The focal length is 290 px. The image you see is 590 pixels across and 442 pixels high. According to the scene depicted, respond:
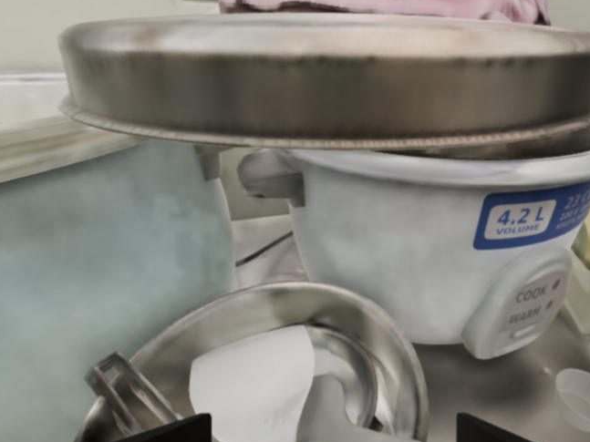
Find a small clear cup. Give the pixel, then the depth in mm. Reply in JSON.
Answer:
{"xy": [571, 397], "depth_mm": 220}

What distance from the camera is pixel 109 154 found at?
0.214 metres

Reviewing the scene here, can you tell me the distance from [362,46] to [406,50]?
0.015 meters

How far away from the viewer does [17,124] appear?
7.00 inches

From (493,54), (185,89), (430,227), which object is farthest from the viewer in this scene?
(430,227)

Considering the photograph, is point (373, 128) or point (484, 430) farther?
point (373, 128)

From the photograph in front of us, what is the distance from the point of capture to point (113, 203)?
0.220 m

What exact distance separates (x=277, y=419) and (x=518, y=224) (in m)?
0.211

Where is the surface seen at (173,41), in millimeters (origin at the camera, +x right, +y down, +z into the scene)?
(-39, -64, 122)

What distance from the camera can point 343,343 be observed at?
26.3 cm

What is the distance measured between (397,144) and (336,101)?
2.6 centimetres

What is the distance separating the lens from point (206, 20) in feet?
0.412

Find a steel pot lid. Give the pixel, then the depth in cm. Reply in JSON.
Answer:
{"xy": [430, 93], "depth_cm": 10.0}

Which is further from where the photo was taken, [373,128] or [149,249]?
[149,249]

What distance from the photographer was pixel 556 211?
7.05 inches

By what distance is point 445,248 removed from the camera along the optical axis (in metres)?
0.201

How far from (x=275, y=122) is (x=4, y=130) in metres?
0.135

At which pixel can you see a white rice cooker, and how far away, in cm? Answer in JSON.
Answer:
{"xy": [386, 238], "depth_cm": 22.0}

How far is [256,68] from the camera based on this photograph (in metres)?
0.111

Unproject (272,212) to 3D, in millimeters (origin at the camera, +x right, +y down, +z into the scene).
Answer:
(-28, -12, 619)
